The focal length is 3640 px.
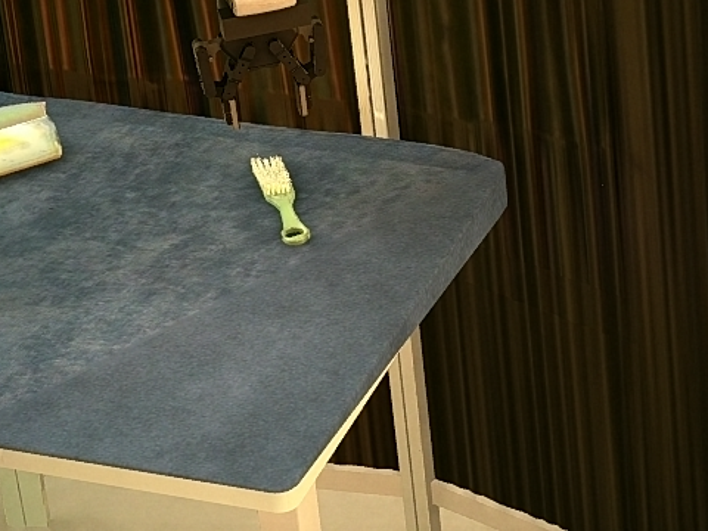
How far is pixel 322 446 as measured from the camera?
3.506 m

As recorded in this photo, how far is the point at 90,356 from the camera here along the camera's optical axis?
3.669 meters

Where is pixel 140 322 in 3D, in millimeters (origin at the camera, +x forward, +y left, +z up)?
(3713, 217, -58)

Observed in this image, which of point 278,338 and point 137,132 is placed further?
point 137,132

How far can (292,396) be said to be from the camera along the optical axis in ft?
11.731

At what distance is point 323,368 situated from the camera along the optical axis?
3612 millimetres

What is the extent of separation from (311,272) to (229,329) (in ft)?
0.417

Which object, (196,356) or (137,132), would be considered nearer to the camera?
(196,356)

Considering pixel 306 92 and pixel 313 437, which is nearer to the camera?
pixel 313 437

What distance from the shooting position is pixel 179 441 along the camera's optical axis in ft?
11.574

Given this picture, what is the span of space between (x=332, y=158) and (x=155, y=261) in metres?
0.259

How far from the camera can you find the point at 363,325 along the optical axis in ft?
12.041

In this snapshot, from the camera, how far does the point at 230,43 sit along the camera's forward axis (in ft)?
12.353

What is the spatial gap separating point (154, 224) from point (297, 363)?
32.5 cm

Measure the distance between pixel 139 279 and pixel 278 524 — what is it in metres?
0.304

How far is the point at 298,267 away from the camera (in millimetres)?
3772

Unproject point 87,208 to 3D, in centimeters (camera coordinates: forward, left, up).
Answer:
(391.1, 28.6, 6.1)
